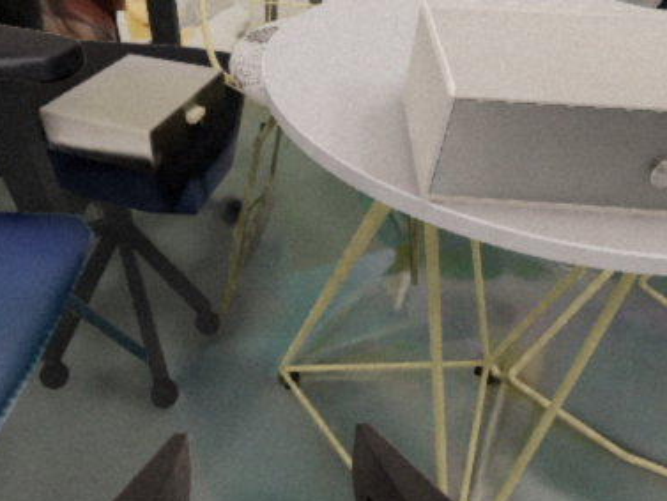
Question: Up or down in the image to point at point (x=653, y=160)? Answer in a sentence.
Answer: As shown by the wrist cam, the gripper reaches point (x=653, y=160) in aim by moving up.

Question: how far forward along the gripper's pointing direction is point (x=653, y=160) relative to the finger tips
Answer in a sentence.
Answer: The forward offset of point (x=653, y=160) from the gripper's fingertips along the tool axis is 19.6 centimeters.

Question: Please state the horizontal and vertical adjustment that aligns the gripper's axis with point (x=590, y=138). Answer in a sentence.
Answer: Depth aside, aligning with point (x=590, y=138) needs a move of 17.8 centimeters right and 3.1 centimeters up.

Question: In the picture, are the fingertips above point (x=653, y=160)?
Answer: No.

